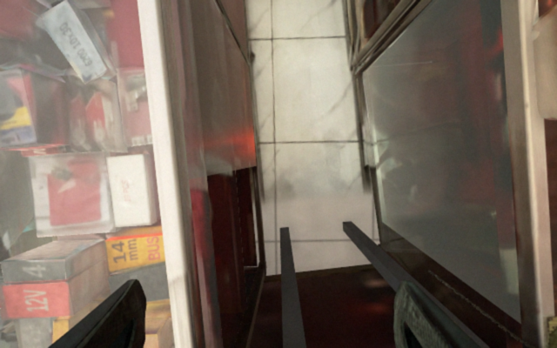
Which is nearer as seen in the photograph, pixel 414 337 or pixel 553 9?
pixel 414 337

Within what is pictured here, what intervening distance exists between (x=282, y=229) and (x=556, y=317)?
1.004 m

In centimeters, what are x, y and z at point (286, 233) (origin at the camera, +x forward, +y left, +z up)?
(130.0, -3.6, -26.1)

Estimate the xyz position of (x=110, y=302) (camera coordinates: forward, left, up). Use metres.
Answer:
(0.091, 0.052, -0.040)

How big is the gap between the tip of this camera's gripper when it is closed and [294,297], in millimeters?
667

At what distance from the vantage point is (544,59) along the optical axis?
425 millimetres

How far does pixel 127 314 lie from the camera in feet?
0.309

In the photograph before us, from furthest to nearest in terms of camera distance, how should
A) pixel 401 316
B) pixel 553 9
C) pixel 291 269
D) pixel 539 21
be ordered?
pixel 291 269
pixel 539 21
pixel 553 9
pixel 401 316

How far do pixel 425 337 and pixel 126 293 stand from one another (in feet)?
0.300

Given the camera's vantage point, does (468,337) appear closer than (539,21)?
Yes

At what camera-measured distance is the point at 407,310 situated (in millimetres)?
95

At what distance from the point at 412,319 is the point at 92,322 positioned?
0.307ft

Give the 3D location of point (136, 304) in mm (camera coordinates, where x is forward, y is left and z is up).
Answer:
(101, 48, -44)

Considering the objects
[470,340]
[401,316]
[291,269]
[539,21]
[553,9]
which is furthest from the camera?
[291,269]

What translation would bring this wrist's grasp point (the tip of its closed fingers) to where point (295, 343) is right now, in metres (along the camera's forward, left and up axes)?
(0.440, -0.035, -0.268)

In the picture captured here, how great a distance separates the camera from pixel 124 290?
98 millimetres

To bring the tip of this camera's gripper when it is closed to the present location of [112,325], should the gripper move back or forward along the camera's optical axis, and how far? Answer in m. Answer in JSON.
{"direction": "back", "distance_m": 0.019}

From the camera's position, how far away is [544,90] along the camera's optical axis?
43.1 cm

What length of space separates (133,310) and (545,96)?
570 millimetres

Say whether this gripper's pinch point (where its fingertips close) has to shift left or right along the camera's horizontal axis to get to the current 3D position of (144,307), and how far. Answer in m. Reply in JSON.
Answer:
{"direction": "left", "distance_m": 0.045}

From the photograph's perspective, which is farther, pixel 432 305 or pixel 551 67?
pixel 551 67

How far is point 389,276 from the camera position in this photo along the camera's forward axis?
32.43 inches

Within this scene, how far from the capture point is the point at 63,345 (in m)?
0.074

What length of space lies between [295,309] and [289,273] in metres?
0.201

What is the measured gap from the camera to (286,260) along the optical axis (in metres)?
0.972

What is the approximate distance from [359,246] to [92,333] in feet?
3.704

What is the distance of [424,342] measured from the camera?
8.5 centimetres
